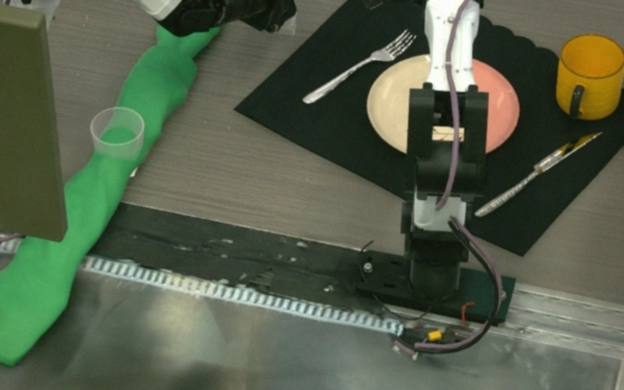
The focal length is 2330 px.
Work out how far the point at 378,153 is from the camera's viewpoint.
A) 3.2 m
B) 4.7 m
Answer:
A
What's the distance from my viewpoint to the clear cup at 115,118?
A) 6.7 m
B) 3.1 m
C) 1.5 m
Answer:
B
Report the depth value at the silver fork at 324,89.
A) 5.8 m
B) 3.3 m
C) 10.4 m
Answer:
B
